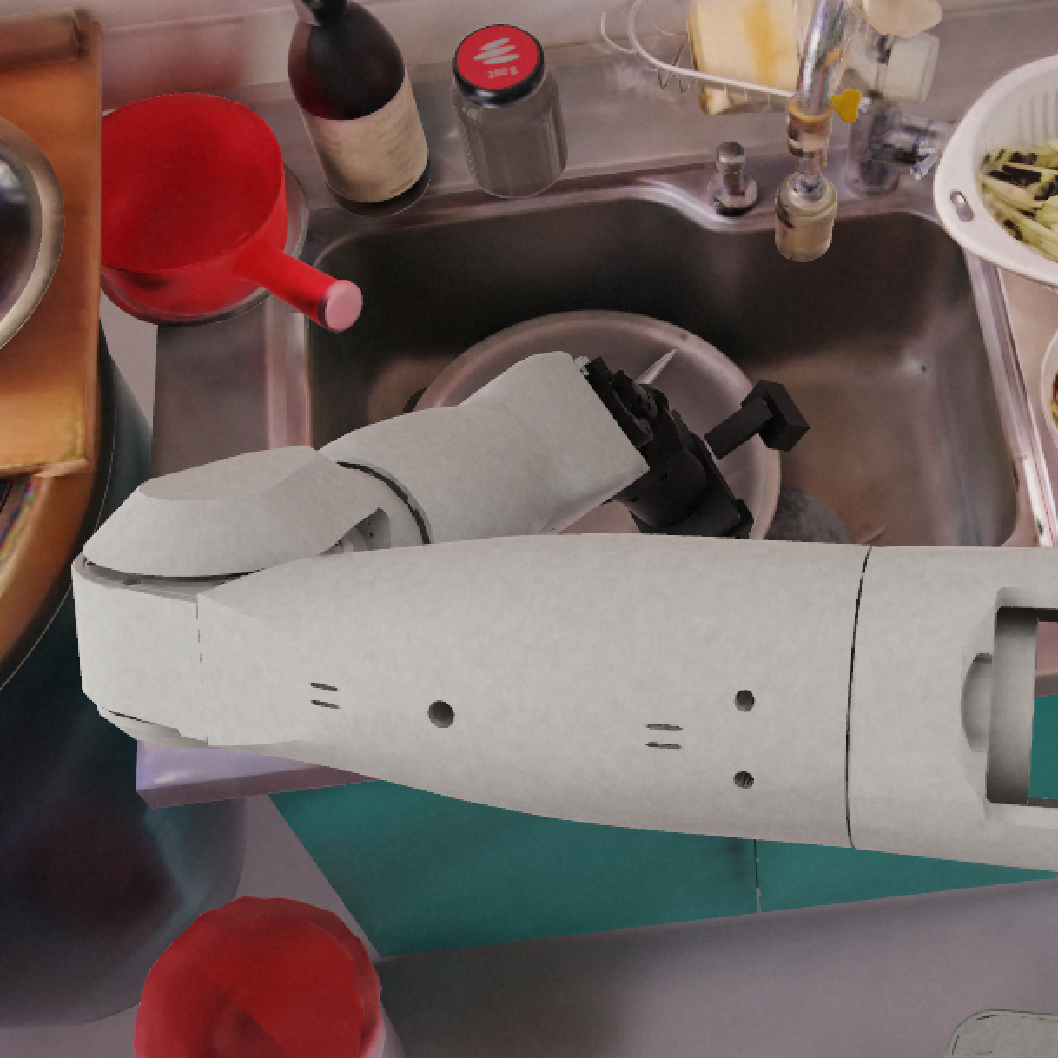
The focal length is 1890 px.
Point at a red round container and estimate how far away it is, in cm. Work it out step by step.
Pixel: (185, 205)
Edge pixels: (231, 305), (234, 100)
Size in the image = sqrt((234 - 231)^2 + (305 - 100)^2) = 205 px
Physical size: about 16.6 cm
Depth = focal length * physical size / size in the image = 1890 * 16.6 / 205 = 153.0 cm
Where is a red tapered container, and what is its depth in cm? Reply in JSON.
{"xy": [214, 1025], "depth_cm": 193.9}
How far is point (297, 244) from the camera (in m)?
1.546
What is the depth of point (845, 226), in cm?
158.0
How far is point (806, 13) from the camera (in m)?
1.241
